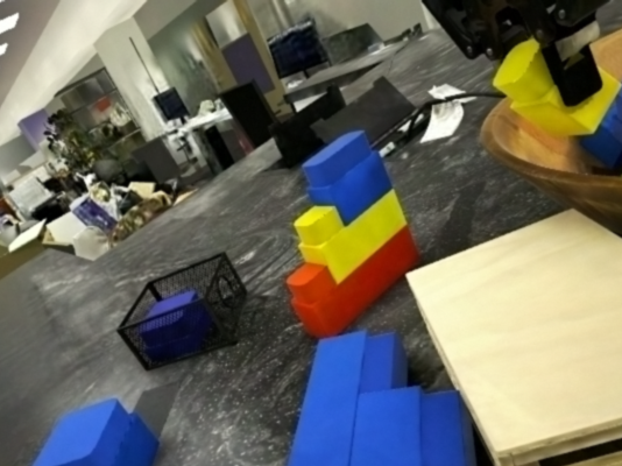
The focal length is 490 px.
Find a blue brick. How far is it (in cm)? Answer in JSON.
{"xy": [334, 179], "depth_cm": 40.0}
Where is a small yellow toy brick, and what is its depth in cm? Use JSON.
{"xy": [534, 86], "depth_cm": 27.7}
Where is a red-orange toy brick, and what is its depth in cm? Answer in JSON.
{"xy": [352, 297], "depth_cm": 42.4}
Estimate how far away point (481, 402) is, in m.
0.222
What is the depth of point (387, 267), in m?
0.441
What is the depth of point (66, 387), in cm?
59.7
